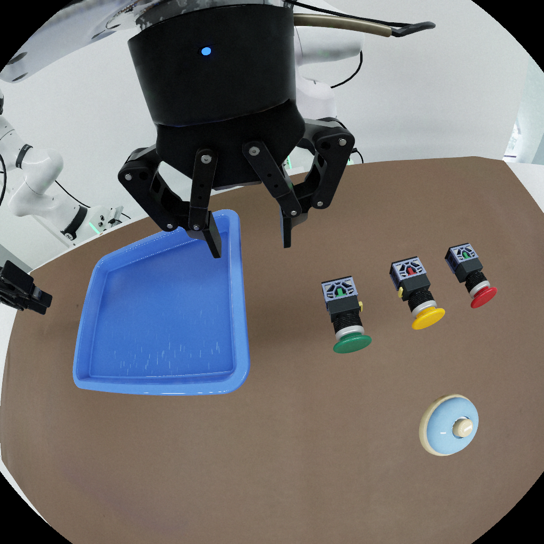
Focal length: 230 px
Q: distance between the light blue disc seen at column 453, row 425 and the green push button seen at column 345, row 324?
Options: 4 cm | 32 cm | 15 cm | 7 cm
15 cm
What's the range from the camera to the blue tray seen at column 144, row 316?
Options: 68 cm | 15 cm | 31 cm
31 cm
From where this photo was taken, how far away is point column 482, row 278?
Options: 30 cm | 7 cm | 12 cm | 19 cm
19 cm
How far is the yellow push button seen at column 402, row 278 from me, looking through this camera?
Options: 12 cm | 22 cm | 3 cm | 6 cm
22 cm
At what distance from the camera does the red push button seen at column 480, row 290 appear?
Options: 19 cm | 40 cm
19 cm
